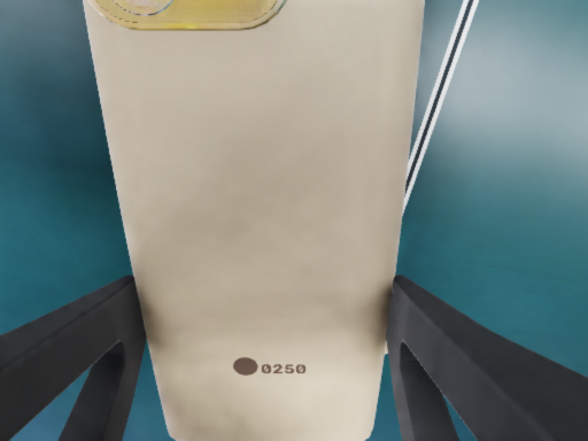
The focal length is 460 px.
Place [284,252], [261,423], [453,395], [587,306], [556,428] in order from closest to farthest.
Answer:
[556,428], [453,395], [284,252], [261,423], [587,306]

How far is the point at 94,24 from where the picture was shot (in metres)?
0.069

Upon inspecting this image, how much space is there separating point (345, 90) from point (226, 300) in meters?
0.047

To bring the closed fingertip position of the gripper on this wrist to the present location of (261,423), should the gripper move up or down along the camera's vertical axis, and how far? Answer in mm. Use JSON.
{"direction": "down", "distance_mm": 31}

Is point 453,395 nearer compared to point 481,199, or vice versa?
point 453,395

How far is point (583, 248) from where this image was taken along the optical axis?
0.440 feet

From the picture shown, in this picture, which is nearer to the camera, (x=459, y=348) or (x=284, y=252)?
(x=459, y=348)

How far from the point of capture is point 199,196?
8.2 centimetres

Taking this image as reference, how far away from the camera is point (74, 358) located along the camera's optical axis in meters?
0.071

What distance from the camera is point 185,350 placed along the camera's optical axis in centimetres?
9.9

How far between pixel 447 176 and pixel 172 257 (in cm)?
7.6

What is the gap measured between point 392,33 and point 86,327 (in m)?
0.066

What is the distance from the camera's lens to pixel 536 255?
13.5 centimetres

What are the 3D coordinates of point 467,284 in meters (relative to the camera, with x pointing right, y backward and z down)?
(0.053, -0.141, 0.020)

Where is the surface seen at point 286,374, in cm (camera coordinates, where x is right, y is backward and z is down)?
(-0.2, -10.3, 3.4)

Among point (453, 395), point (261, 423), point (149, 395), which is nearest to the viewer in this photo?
point (453, 395)

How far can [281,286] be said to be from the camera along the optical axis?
9.1cm

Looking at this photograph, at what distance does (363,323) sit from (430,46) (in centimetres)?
6.6

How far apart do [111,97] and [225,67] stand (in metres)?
0.019

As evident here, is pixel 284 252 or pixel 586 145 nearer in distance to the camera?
pixel 284 252

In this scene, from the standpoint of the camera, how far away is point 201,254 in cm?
8.7

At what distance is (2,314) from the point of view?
15.0cm

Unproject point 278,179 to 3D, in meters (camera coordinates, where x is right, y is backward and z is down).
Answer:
(-0.003, -0.080, -0.007)

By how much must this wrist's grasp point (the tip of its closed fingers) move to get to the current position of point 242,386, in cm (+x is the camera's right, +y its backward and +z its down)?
(-0.5, -0.2, 2.0)

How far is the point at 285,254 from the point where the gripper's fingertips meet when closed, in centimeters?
1.9

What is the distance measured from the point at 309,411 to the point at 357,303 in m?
0.034

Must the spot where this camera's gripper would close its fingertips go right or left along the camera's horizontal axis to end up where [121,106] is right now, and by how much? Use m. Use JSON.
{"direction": "left", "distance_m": 0.022}
